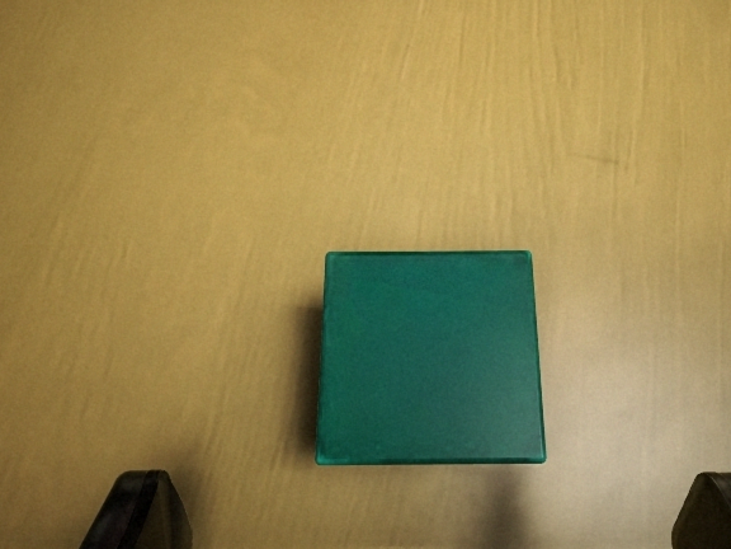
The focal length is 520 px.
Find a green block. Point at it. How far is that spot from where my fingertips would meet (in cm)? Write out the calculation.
Where the fingertips would meet: at (432, 441), depth ≈ 10.0 cm
Green block: at (411, 376), depth ≈ 11.7 cm
Forward = object depth - fingertip depth = 11.7 - 10.0 = 1.7 cm
Right of the fingertips ≈ -0.4 cm
Down from the fingertips ≈ -0.9 cm
Distance = sqrt(forward^2 + right^2 + down^2) = sqrt(1.7^2 + (-0.4)^2 + (-0.9)^2) = 2.0 cm
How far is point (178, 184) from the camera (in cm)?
18.8
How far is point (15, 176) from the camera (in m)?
0.189
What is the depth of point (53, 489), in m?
0.157
